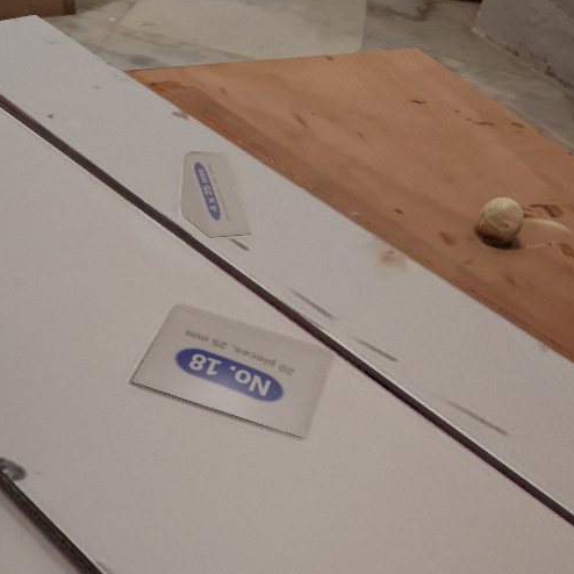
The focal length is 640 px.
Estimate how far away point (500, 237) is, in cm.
62.5
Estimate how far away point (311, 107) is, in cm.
75.9
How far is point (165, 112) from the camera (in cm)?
60.7
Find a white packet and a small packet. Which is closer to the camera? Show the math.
White packet: at (280, 400), depth: about 40.8 cm
Small packet: at (201, 189), depth: about 52.9 cm
Compare the depths: 40.8 < 52.9
Answer: white packet
